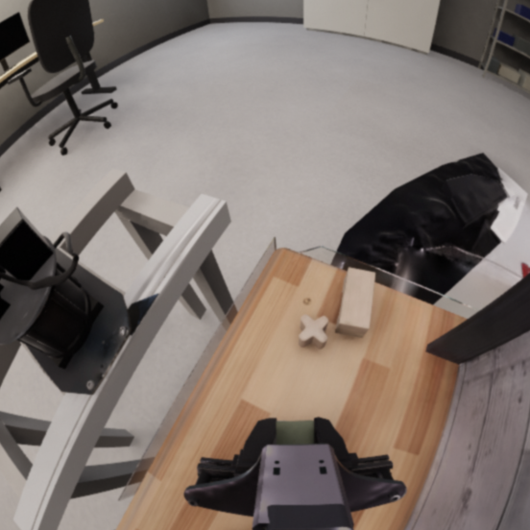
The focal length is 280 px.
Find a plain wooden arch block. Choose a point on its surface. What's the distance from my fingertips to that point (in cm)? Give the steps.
Where the fingertips would meet: at (292, 434), depth ≈ 15.7 cm
Plain wooden arch block: at (347, 324), depth ≈ 24.4 cm
Ahead = object depth − fingertip depth = 24.4 − 15.7 = 8.7 cm
Right of the fingertips ≈ 5.0 cm
Down from the fingertips ≈ -5.5 cm
Straight-line distance = √(ahead² + right² + down²) = √(8.7² + 5.0² + (-5.5)²) = 11.4 cm
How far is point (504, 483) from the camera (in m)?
0.095
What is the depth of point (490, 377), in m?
0.175
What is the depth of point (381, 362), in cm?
25.0
